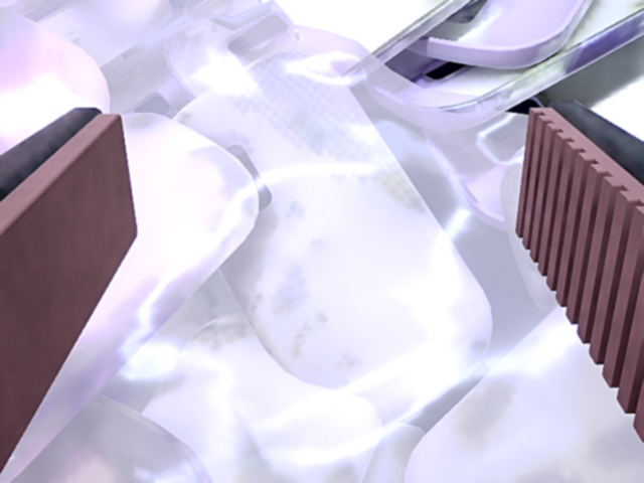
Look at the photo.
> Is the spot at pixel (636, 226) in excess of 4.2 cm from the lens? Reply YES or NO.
YES
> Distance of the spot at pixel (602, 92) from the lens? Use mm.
182 mm
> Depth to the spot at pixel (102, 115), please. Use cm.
9.7 cm
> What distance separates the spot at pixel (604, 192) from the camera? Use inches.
2.8 in
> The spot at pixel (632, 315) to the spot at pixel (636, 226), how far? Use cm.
0.9 cm
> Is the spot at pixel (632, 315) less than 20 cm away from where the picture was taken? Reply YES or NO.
YES
